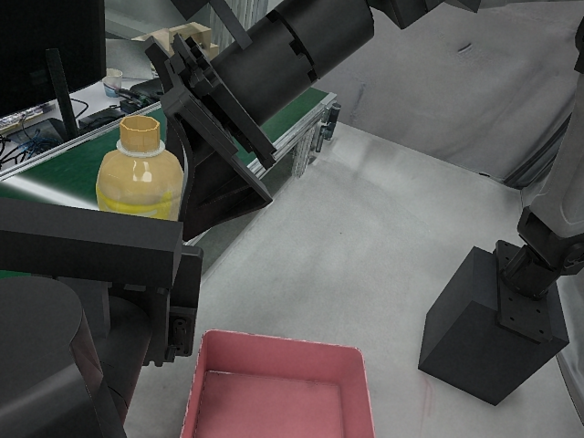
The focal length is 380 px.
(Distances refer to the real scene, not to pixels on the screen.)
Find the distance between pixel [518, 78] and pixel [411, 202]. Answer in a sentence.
Measured in 3D, the distance from pixel [518, 78] to pixel [411, 202] is 0.515 m.
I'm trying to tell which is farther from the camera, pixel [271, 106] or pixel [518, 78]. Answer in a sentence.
For pixel [271, 106] versus pixel [518, 78], the deeper object is pixel [518, 78].
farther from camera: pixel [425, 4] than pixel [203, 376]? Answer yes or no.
No.
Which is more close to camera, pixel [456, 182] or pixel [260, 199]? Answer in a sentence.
Looking at pixel [456, 182] and pixel [260, 199], the camera sits closer to pixel [260, 199].
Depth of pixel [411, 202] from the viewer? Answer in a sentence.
Pixel [411, 202] lies at roughly 1.123 m from the camera.
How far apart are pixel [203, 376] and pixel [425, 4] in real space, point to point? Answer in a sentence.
The real-world distance between pixel [203, 376] and pixel [425, 4] is approximately 0.564 m.
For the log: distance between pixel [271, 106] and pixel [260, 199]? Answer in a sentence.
Between pixel [271, 106] and pixel [260, 199], the distance is 0.066 m.
